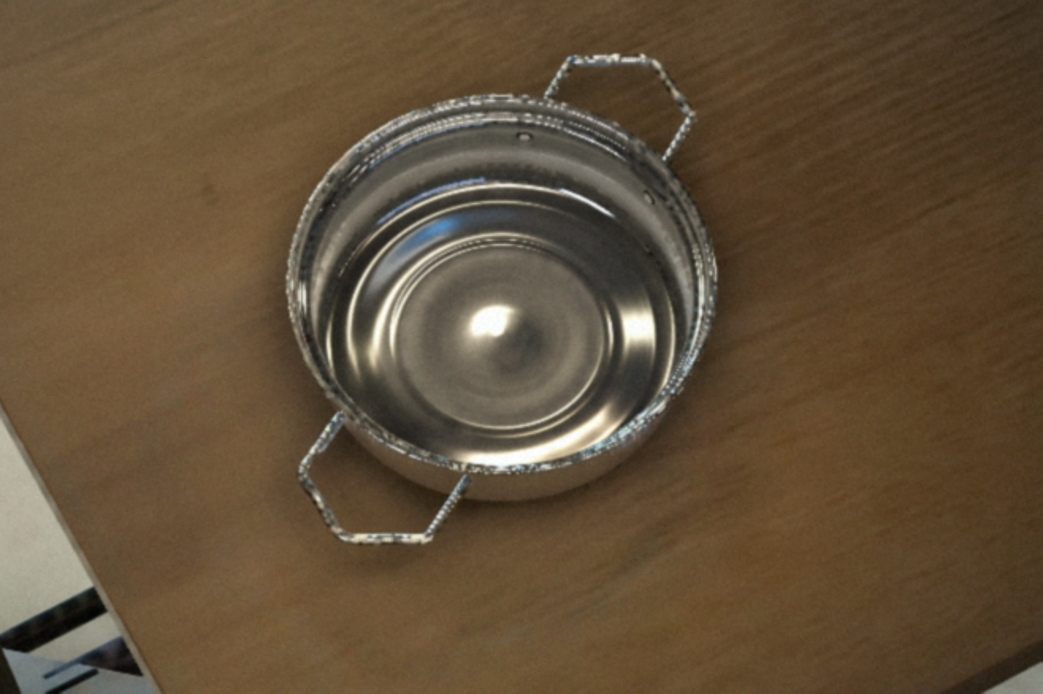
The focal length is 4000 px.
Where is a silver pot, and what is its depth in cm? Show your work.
Location: (446, 335)
Edge pixels: (307, 366), (708, 228)
Apparent span = √((708 − 307)² + (366 − 228)²) = 424 px
True span ≈ 9.9 cm
Depth = focal length × true span / apparent span = 4000 × 9.9 / 424 = 93.4 cm
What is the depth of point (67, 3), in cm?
100.0
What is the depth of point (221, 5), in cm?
99.9
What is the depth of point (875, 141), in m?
0.978
